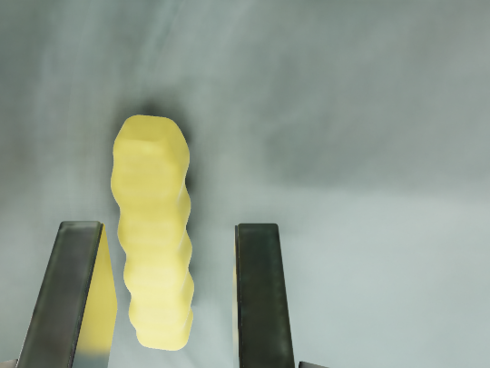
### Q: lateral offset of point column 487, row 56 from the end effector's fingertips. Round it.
5cm right

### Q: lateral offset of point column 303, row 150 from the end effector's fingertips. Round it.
2cm right

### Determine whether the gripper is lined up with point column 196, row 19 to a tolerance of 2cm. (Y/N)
N

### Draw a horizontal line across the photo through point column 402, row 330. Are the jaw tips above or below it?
above

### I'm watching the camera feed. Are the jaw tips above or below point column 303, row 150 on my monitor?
below

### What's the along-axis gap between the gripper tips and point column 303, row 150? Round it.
1cm

